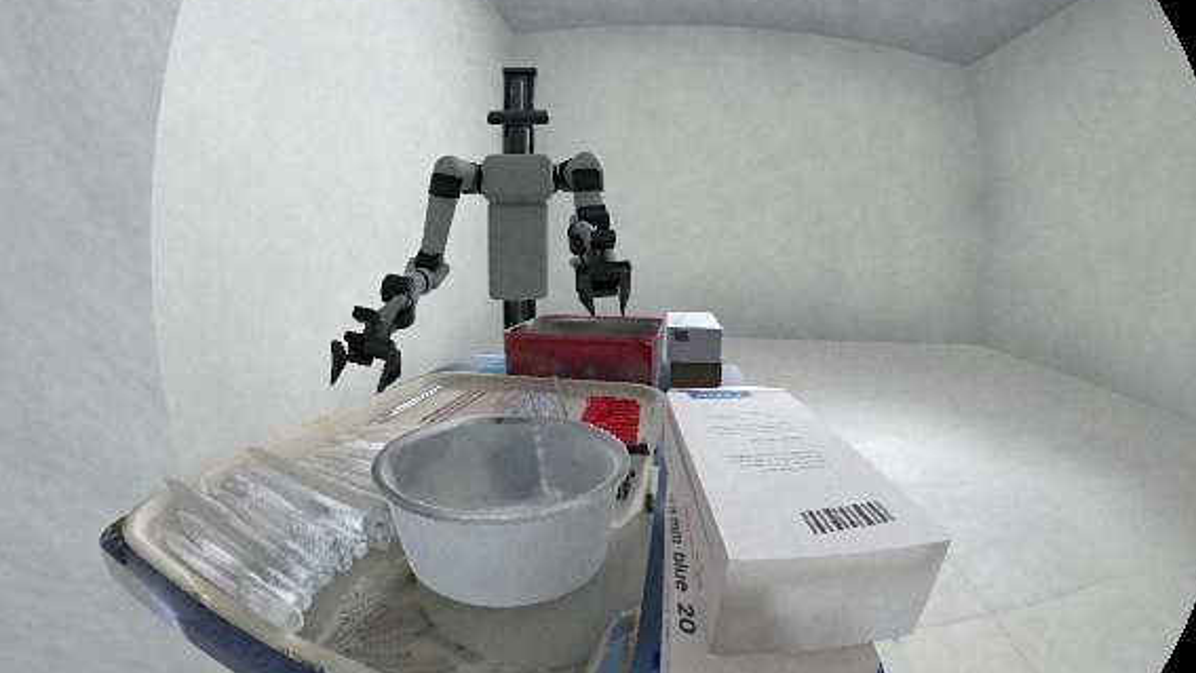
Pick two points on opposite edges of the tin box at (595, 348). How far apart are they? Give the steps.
True size ~ 16.8 cm
Edges: (504, 343), (661, 352)
Size in pixels = sqrt((661 - 504)**2 + (352 - 343)**2) = 157 px
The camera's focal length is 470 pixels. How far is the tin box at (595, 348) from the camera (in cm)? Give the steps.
Depth = focal length * true size / size in pixels = 470 * 16.8 / 157 = 50.3 cm
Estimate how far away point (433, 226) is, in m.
1.163
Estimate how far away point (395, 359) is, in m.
0.797
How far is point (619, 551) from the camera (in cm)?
19.7
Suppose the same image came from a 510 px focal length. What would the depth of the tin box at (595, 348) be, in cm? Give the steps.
Depth = focal length * true size / size in pixels = 510 * 16.8 / 157 = 54.6 cm
